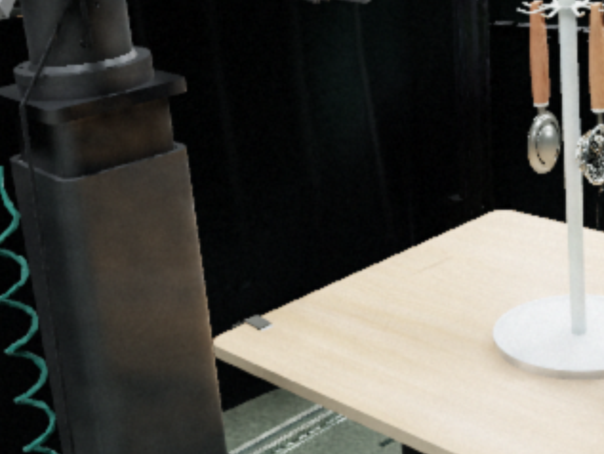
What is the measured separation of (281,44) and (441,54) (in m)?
0.47

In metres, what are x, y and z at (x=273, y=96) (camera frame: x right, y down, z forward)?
(-0.064, -0.292, 2.570)

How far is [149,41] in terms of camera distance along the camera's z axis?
7.754 feet

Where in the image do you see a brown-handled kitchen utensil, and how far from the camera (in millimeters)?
[540,42], 1290 millimeters

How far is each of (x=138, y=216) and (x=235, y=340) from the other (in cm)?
39.7

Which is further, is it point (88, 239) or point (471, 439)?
point (471, 439)

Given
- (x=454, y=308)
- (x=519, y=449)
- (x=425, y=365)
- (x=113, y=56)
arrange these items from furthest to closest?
(x=454, y=308)
(x=425, y=365)
(x=519, y=449)
(x=113, y=56)

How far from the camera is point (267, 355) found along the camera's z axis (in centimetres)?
145.7

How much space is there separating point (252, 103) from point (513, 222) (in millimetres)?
923

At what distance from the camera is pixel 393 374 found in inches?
54.07

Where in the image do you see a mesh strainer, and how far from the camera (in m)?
[599,88], 1.258 m

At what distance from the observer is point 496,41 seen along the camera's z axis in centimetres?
269.1

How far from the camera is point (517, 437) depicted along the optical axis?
3.984ft

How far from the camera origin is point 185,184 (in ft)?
3.85

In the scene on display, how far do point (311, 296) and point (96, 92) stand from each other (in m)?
0.60

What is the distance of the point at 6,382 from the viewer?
237.0 centimetres

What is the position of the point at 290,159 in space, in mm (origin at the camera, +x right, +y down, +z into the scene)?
(-26, -154, 2629)

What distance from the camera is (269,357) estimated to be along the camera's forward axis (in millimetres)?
1451

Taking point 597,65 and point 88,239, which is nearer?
point 88,239
